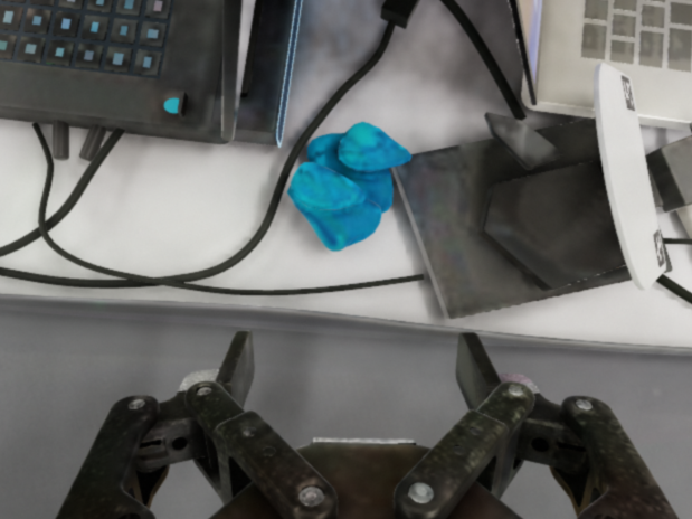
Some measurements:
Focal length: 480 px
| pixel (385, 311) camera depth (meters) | 0.313 |
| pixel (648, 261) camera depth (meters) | 0.265 |
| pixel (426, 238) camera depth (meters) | 0.303 |
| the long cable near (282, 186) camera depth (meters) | 0.306 |
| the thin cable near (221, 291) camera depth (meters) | 0.301 |
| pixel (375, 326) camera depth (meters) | 0.292 |
